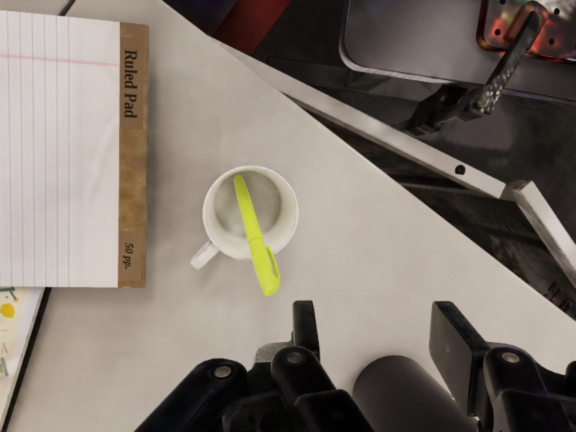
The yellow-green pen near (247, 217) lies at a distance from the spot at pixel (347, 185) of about 4.5in.
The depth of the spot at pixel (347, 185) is 16.9in.
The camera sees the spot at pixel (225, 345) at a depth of 17.0in.
